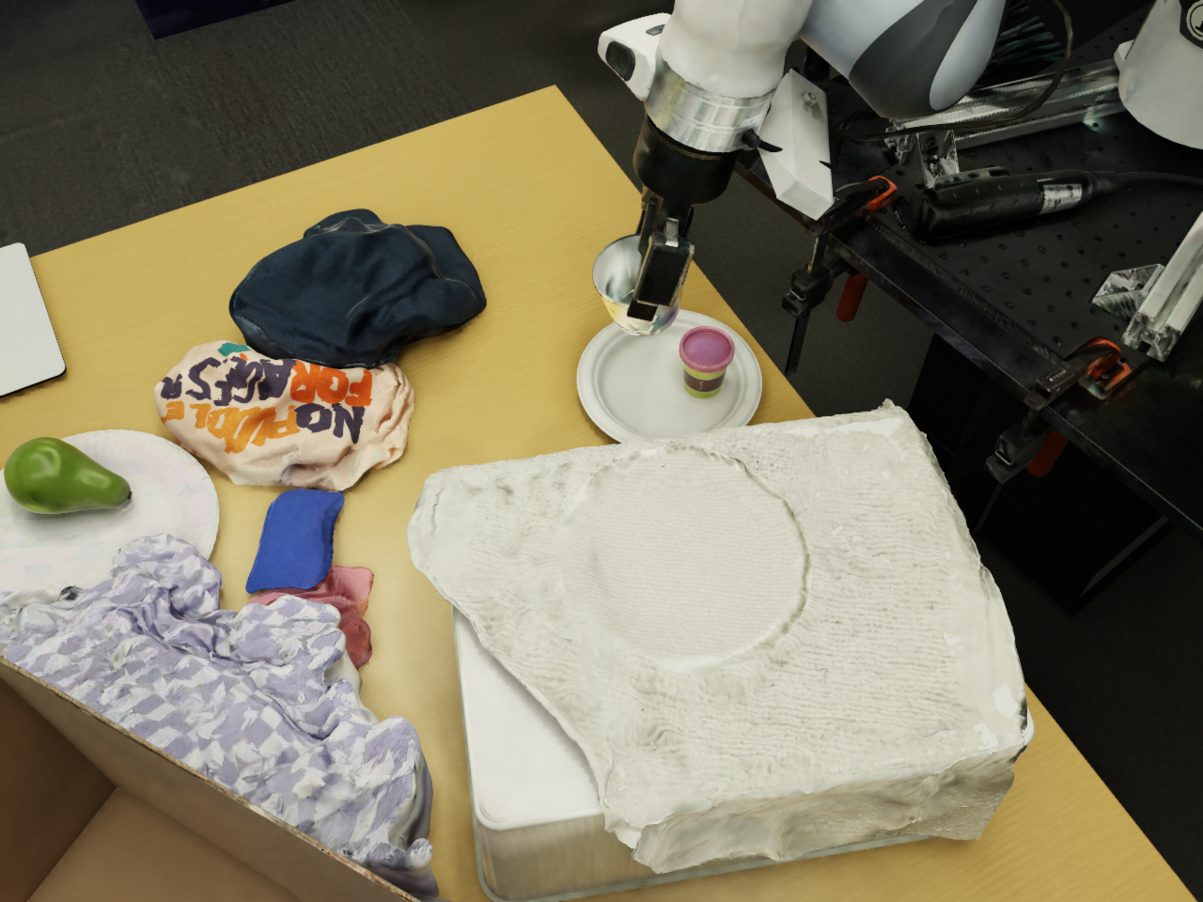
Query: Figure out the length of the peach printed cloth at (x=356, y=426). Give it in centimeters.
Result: 22.3 centimeters.
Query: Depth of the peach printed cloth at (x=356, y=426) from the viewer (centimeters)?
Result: 102.9 centimeters.
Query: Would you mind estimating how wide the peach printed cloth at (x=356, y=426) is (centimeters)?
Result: 11.4 centimeters.
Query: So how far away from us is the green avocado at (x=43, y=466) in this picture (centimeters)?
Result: 95.8 centimeters.
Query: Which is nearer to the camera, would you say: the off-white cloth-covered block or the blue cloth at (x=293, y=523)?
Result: The off-white cloth-covered block.
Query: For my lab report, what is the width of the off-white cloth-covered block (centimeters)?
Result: 33.3 centimeters.
